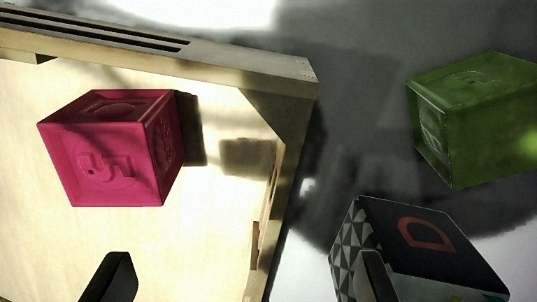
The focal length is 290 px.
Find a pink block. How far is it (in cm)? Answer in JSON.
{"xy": [134, 130], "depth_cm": 14.9}
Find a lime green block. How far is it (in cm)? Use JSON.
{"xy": [473, 116], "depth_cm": 15.1}
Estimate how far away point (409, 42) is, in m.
0.181
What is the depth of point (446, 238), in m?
0.207
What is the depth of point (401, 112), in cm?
20.4
